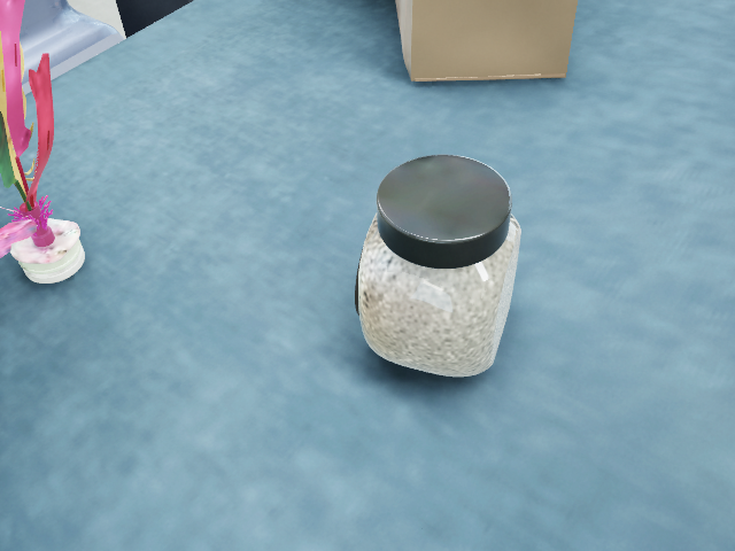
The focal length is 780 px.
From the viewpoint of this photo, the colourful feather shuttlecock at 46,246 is 477 mm away.
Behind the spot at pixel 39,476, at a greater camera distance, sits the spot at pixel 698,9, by 295 mm.
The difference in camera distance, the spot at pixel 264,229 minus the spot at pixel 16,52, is 97 mm.
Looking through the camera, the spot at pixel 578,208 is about 514 mm away.
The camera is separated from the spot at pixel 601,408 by 407 mm.
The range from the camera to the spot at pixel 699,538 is 357 mm.
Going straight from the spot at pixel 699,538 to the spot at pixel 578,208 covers 228 mm.
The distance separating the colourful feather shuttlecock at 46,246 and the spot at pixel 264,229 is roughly 134 mm.
